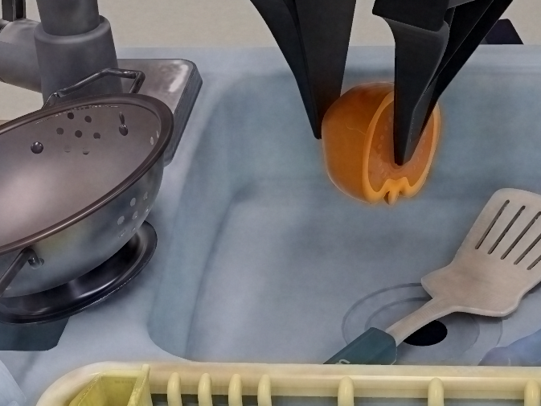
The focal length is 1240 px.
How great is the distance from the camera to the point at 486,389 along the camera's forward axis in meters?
0.334

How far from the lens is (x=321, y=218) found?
1.785 ft

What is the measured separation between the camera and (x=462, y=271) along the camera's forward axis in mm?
496

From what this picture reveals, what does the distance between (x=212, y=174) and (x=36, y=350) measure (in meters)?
0.121

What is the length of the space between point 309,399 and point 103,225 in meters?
0.079

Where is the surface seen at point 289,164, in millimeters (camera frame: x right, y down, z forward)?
(9, -17, 556)

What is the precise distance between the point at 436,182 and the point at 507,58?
0.063 meters

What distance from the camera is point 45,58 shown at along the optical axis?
0.456 metres

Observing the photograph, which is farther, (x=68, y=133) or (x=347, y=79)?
(x=347, y=79)

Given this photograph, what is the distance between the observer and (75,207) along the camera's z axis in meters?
0.428

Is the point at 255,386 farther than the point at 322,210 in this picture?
No

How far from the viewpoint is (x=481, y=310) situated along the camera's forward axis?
469mm

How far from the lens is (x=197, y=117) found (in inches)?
19.76

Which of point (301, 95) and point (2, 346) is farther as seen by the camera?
point (301, 95)

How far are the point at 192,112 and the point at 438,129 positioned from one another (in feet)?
0.326

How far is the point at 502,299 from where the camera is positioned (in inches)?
18.80

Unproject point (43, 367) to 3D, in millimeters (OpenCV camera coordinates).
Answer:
(-66, 48, 362)
